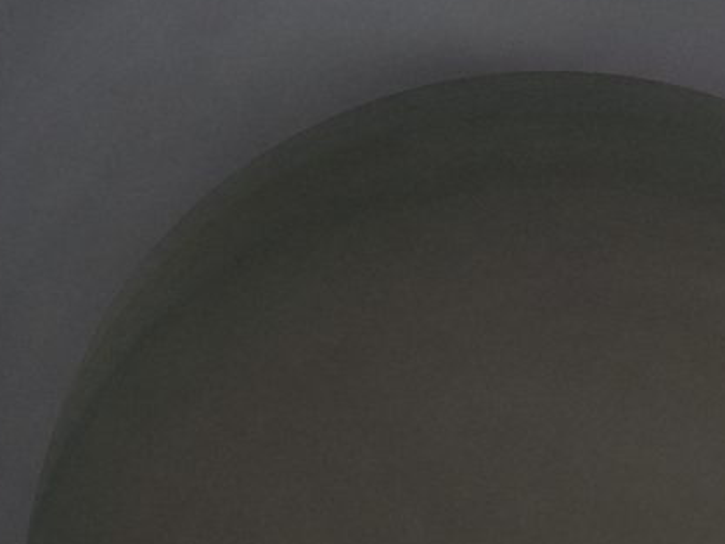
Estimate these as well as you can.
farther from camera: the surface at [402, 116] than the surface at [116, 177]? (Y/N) N
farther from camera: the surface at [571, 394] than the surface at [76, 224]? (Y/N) N
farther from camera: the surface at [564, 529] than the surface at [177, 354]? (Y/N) N
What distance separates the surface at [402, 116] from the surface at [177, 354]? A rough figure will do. I'd say 3 cm.
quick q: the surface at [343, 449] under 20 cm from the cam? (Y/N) Y
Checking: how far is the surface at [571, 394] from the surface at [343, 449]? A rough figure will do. That's roughly 2 cm.
